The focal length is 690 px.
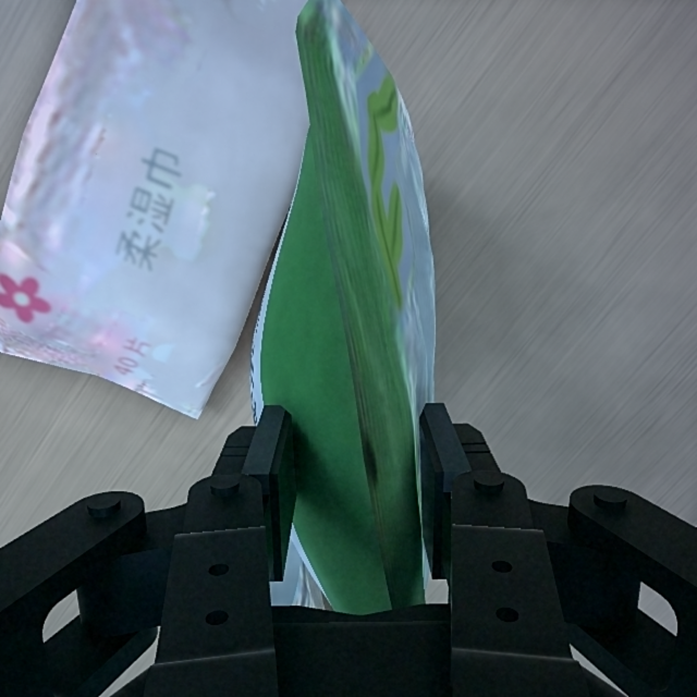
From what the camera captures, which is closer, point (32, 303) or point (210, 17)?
point (210, 17)

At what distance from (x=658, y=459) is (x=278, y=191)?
217mm

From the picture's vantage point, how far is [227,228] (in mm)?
262

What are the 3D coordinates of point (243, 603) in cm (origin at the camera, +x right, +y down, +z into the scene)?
(-1.2, 2.9, 7.8)

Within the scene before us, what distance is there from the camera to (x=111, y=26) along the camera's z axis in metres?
0.245

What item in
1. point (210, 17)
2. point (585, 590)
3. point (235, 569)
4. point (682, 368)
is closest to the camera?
point (235, 569)

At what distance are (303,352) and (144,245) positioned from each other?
14.5 cm

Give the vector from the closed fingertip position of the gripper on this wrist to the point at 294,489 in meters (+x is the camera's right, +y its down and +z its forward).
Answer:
(-0.013, 0.008, 0.000)

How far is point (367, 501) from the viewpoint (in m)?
0.117

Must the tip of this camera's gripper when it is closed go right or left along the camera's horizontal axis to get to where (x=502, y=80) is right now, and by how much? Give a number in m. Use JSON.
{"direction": "right", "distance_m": 0.061}

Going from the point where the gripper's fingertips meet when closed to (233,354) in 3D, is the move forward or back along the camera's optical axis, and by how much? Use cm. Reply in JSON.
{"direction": "forward", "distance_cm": 15.9}

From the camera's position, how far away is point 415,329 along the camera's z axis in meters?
0.142

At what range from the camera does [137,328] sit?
0.271 meters

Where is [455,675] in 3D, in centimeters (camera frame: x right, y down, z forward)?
(1.0, 3.0, 6.3)

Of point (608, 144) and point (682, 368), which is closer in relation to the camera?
point (608, 144)

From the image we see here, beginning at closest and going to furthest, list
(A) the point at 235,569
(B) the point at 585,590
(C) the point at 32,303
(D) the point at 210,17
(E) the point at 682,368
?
(A) the point at 235,569, (B) the point at 585,590, (D) the point at 210,17, (C) the point at 32,303, (E) the point at 682,368

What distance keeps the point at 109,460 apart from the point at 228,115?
173 mm

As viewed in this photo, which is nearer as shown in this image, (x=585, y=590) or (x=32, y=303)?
(x=585, y=590)

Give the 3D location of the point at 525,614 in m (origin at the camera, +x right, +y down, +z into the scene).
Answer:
(0.019, 0.029, 0.075)

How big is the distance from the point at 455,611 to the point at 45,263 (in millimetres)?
237

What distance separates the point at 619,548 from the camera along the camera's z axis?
9.9 cm

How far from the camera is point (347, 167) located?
126mm

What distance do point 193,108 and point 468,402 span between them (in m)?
0.173

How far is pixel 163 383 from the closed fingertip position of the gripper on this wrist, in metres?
0.157

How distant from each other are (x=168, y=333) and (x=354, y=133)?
0.529 ft

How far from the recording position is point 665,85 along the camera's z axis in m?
0.278

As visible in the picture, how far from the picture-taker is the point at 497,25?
27.2cm
